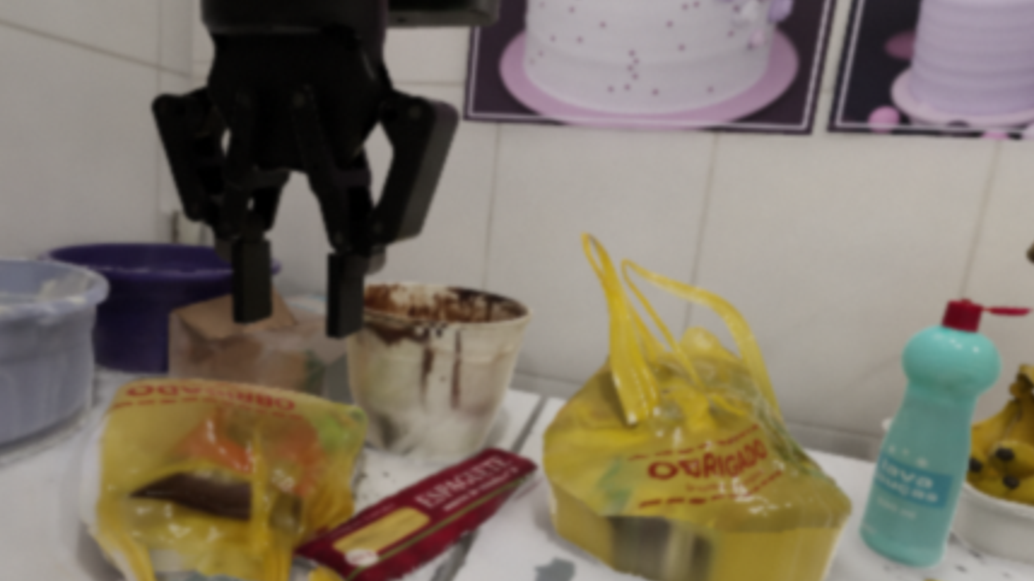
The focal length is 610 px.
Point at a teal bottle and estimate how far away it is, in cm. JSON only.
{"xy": [907, 519], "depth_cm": 52.2}
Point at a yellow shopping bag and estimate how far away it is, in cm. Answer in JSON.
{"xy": [290, 466], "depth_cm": 48.8}
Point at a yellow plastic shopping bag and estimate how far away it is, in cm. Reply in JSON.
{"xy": [760, 524], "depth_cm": 44.6}
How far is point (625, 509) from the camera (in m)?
0.469
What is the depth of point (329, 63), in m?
0.240
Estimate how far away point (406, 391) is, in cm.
60.1
